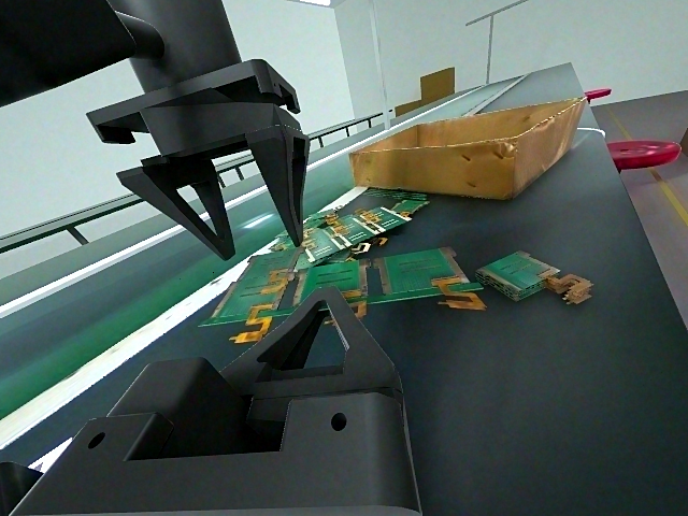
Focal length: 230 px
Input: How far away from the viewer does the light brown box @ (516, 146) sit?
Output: 30.2 cm
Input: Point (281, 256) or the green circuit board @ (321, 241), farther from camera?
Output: the green circuit board @ (321, 241)
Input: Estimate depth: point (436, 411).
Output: 14.2 cm
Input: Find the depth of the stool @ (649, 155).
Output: 97.3 cm
